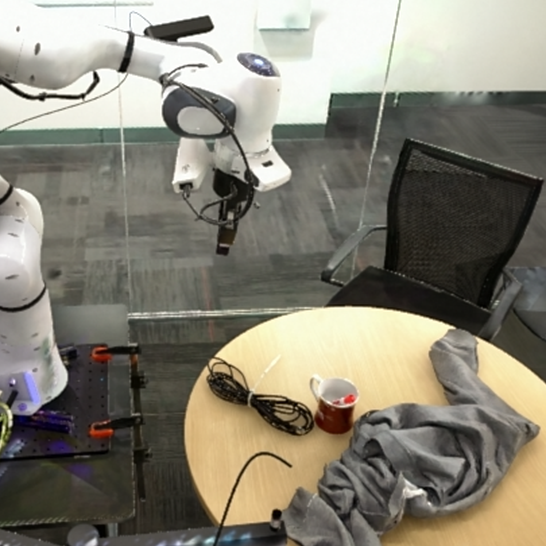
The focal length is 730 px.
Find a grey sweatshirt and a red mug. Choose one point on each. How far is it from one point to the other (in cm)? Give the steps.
Grey sweatshirt: pixel (464, 461), depth ≈ 153.9 cm
Red mug: pixel (326, 391), depth ≈ 170.0 cm
Offset in the image plane ≈ 28.8 cm
Depth offset = 170.0 − 153.9 = 16.1 cm
Total distance = √(offset in the image plane² + depth offset²) = √(28.8² + 16.1²) = 33.0 cm
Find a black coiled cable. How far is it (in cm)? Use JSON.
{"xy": [225, 387], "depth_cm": 173.8}
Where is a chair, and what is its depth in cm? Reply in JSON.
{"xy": [432, 192], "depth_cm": 246.1}
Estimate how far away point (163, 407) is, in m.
2.746
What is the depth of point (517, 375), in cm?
183.5
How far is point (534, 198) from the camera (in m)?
2.247
